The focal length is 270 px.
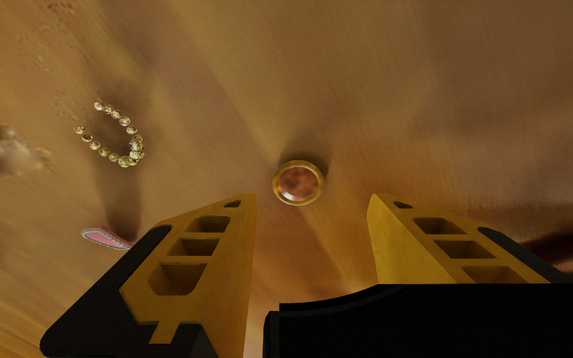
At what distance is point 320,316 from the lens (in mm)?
16

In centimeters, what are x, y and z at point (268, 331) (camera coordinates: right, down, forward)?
(-0.1, 0.9, 1.6)

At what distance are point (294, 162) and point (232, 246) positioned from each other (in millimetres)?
63

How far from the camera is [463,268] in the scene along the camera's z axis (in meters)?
0.060

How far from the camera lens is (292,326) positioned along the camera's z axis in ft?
0.053

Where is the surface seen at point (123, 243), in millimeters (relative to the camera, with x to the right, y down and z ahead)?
(-82, 33, 134)

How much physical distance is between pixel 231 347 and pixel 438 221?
0.231 ft

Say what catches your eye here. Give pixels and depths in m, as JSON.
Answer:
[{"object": "gold hoop earring", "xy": [135, 143], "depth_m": 0.110}, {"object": "pink oval earring", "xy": [97, 236], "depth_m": 0.133}]

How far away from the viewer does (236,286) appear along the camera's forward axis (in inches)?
2.89

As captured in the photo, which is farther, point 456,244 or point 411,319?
point 456,244

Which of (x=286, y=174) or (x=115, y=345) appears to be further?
(x=286, y=174)

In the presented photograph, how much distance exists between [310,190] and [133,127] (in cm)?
8.2

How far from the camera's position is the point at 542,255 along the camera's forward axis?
0.149 meters

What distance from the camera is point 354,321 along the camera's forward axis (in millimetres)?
16

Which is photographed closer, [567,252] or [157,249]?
[157,249]

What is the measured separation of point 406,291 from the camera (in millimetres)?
15

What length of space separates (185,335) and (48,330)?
23 mm

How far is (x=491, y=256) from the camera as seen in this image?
0.065 metres
